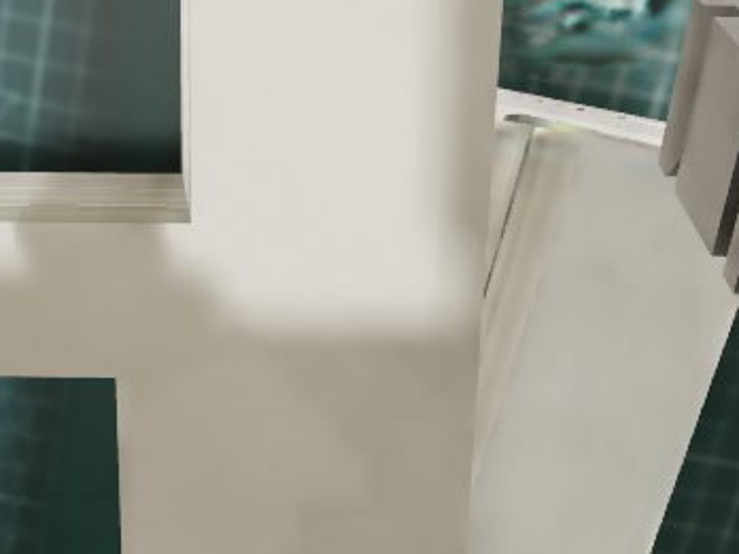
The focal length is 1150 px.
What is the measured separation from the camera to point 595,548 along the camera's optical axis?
0.530ft

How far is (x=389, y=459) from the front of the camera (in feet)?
0.338

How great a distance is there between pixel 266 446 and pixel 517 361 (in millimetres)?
60

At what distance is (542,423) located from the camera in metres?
0.157

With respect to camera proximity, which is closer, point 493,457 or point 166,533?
point 166,533

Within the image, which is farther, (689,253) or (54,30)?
(54,30)

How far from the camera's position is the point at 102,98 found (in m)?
0.279

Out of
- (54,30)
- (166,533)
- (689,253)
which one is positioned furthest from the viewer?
(54,30)

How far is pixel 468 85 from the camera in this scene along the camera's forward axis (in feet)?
0.307

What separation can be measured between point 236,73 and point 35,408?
0.753 feet

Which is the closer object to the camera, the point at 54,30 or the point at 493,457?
the point at 493,457

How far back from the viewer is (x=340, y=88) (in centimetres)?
9.3

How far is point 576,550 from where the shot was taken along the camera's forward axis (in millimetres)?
162

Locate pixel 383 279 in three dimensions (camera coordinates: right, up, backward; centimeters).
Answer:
(0.1, 0.0, -9.8)

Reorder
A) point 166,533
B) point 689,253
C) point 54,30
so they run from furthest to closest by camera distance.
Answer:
point 54,30 > point 689,253 > point 166,533

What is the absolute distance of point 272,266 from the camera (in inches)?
3.82

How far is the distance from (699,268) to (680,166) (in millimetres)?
78

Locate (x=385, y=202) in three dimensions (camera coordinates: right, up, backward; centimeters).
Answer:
(0.1, 0.6, -9.6)

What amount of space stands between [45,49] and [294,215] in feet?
0.656

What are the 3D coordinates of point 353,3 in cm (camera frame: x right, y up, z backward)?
(-0.1, 2.2, -9.1)

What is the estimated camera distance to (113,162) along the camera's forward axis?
11.18 inches

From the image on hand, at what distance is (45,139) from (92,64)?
0.88 inches
